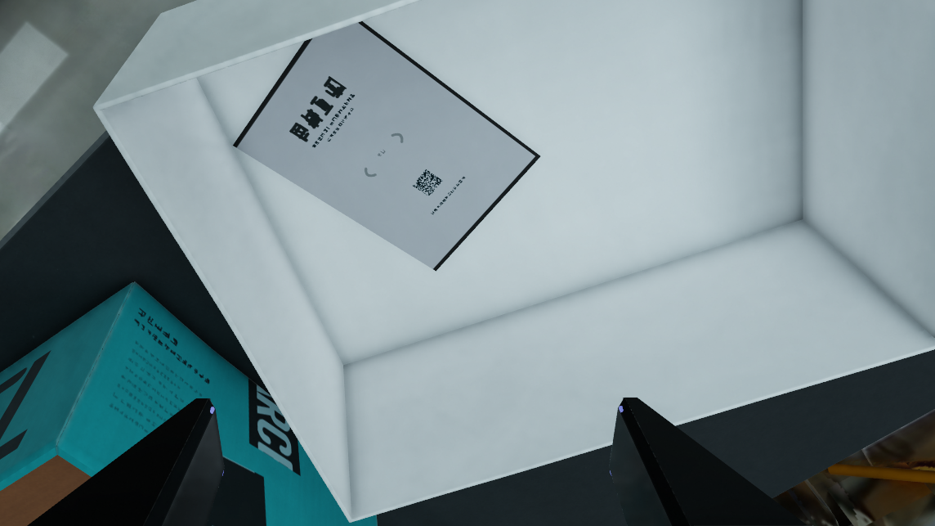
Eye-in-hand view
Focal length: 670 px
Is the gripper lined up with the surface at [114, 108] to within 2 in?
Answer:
no
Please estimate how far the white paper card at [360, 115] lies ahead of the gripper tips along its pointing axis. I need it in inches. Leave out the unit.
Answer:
11.7
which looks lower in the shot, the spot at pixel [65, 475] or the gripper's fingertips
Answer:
the spot at pixel [65, 475]
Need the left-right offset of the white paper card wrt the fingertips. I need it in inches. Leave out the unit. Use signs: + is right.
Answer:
-1.3
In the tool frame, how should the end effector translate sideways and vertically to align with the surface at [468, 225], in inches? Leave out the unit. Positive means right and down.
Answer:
1.5, 3.9
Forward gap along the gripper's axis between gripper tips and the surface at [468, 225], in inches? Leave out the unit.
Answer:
12.4
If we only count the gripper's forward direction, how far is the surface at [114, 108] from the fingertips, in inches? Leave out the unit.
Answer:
6.2
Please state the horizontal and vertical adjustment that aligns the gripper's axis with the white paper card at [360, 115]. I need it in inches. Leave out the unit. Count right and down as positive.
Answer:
-1.3, 0.7
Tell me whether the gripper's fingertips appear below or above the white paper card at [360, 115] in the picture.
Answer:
below
